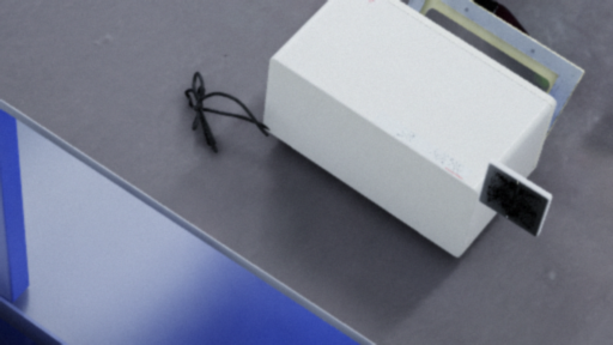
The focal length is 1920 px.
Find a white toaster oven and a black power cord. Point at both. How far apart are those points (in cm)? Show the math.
White toaster oven: at (343, 84), depth ≈ 272.2 cm
Black power cord: at (199, 101), depth ≈ 288.2 cm
Offset across the image ≈ 21.3 cm
Depth offset = 288.2 − 272.2 = 16.0 cm
Total distance = √(offset across the image² + depth offset²) = √(21.3² + 16.0²) = 26.6 cm
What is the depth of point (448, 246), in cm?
278.0
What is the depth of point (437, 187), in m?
2.693
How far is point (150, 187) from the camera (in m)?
2.845
